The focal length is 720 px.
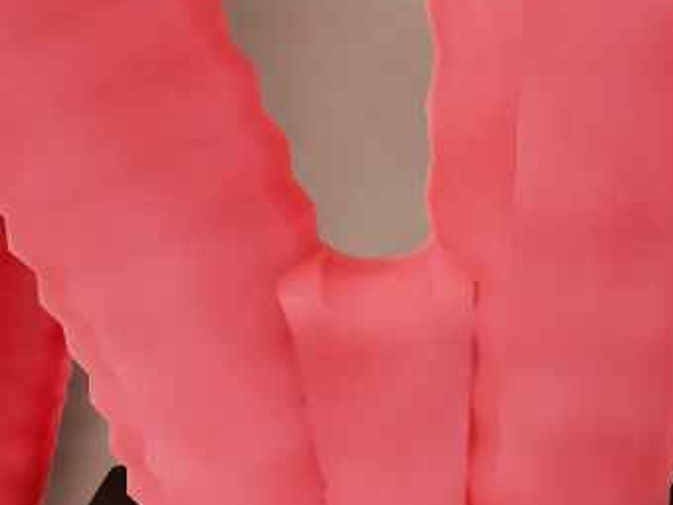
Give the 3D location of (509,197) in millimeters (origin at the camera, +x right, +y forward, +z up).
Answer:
(12, 49, 4)

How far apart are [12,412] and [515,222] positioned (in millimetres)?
169

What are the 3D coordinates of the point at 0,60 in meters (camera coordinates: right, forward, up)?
(-0.021, 0.049, 0.012)

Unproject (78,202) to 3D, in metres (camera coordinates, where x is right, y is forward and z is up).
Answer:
(-0.018, 0.052, 0.003)

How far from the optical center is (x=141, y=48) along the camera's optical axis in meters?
0.049

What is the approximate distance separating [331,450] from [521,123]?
3.0 cm

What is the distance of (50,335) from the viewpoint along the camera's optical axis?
0.592ft

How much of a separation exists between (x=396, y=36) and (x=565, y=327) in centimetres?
13.6

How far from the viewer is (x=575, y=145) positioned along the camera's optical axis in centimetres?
4.6

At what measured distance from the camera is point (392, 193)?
0.187 m

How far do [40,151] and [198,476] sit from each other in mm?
27

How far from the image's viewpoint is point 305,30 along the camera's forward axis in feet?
0.565

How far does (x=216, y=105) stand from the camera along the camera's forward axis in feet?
0.169

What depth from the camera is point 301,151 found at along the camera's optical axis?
0.182 metres

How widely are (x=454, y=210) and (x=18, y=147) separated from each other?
30mm

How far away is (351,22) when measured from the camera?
0.565ft

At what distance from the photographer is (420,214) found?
19.0 cm
